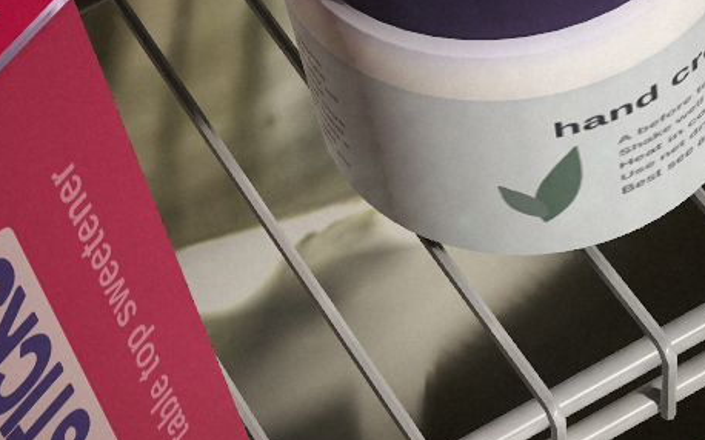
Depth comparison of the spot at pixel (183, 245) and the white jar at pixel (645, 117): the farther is the spot at pixel (183, 245).
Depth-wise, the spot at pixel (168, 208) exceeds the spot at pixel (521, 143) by 0.448 m.
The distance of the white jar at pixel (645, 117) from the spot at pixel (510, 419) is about 0.063 m.
